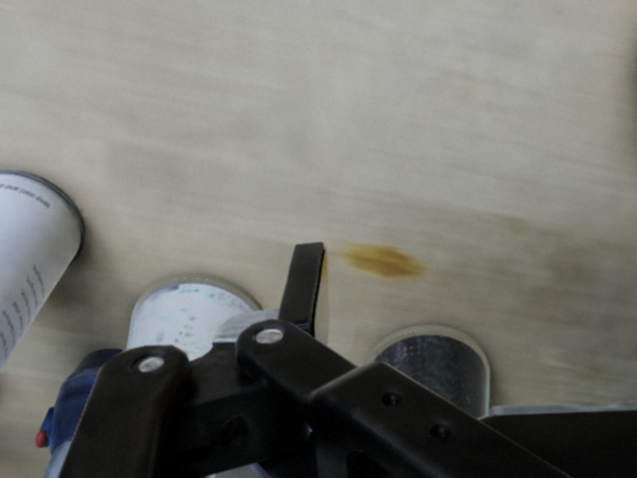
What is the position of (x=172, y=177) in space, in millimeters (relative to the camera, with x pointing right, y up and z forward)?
(-58, 25, 269)

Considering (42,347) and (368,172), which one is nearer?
(368,172)

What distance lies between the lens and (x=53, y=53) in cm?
24.3

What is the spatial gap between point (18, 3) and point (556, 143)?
0.204 meters

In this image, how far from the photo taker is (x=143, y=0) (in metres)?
0.230

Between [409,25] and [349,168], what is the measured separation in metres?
0.062

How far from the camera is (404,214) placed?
0.273m

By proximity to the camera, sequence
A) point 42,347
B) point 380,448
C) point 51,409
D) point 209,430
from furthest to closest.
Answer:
1. point 42,347
2. point 51,409
3. point 209,430
4. point 380,448

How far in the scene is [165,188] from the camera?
0.273 metres

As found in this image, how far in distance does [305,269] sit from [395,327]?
6.98 inches

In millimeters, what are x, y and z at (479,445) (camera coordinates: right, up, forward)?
(20, -25, 80)

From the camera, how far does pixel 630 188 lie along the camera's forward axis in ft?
0.853

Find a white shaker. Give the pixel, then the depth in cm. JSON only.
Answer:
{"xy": [20, 232], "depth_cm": 24.8}

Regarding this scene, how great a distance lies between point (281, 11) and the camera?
0.752ft

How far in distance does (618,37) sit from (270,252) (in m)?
0.164

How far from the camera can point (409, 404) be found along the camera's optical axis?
88 millimetres

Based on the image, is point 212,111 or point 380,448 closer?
point 380,448

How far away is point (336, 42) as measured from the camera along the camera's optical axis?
0.234m
